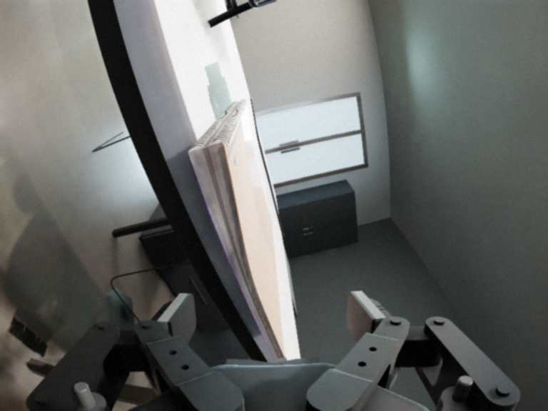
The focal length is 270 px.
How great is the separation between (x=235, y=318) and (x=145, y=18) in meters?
0.314

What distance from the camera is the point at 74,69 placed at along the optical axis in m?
0.868

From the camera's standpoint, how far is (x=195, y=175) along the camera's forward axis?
13.8 cm

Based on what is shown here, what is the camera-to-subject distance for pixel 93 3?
12.7 centimetres

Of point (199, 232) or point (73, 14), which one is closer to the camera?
point (199, 232)

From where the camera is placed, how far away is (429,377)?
79 millimetres

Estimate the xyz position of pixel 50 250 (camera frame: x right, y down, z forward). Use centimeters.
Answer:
(-73.6, 14.9, 66.0)

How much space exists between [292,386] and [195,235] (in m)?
0.194

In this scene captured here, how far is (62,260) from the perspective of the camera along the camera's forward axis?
707 millimetres

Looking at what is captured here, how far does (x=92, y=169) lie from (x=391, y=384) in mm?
1243

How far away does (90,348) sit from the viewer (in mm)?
70

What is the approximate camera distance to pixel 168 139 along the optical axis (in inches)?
6.03

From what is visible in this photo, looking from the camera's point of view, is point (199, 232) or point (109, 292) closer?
point (199, 232)

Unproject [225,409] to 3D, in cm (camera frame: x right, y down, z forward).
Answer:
(-1.1, 4.4, 4.6)

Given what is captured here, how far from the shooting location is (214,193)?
144mm

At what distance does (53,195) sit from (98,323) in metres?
0.951

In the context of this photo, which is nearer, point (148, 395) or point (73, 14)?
point (148, 395)

